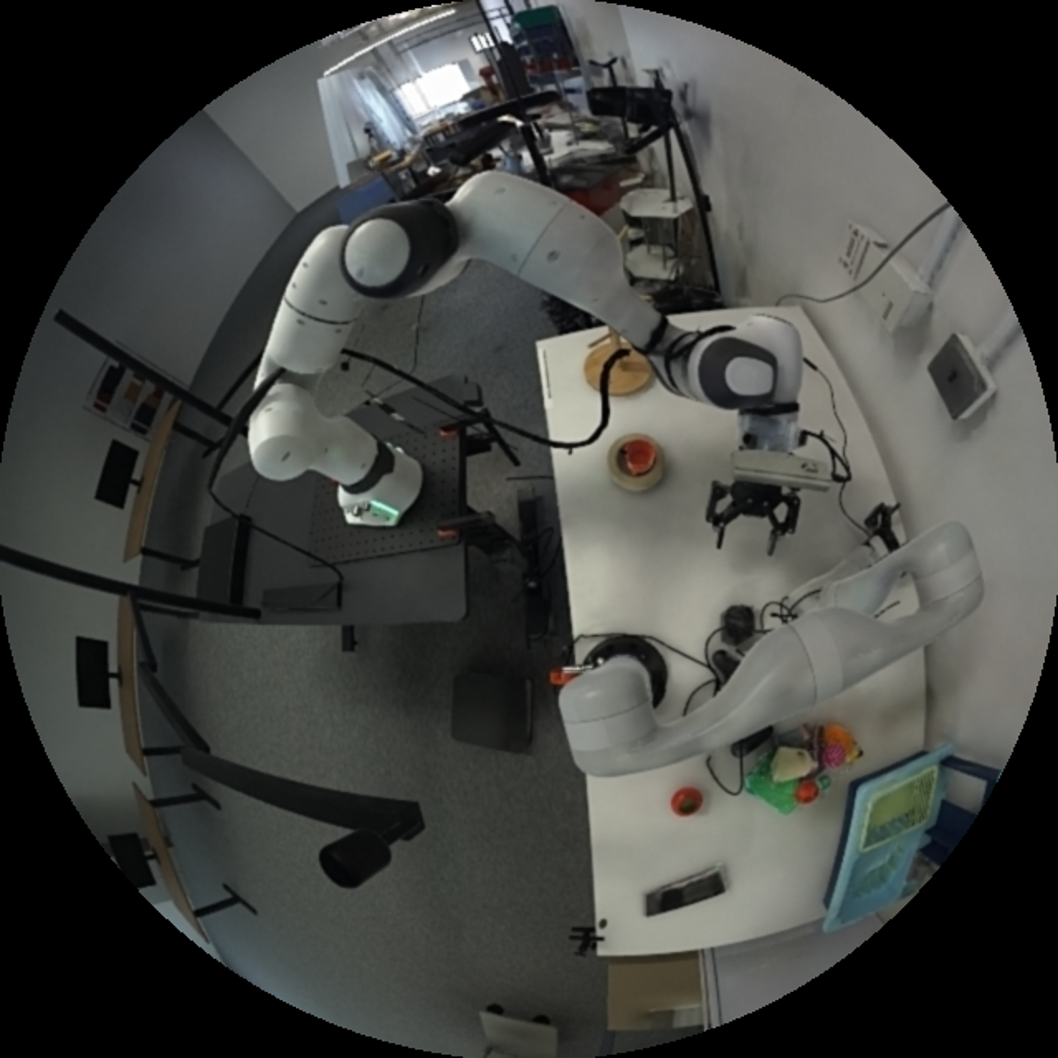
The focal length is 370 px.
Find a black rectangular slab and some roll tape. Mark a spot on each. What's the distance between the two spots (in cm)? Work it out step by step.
Black rectangular slab: pixel (678, 890), depth ≈ 42.8 cm
Roll tape: pixel (643, 481), depth ≈ 67.0 cm
Offset across the image ≈ 80.8 cm
Depth offset = 67.0 - 42.8 = 24.2 cm
Straight-line distance = sqrt(offset across the image^2 + depth offset^2) = sqrt(80.8^2 + 24.2^2) = 84.3 cm
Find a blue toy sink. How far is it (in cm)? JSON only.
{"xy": [857, 784], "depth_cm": 37.7}
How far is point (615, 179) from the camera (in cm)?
79.3
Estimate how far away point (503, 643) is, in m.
1.495
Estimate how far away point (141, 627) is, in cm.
41.2
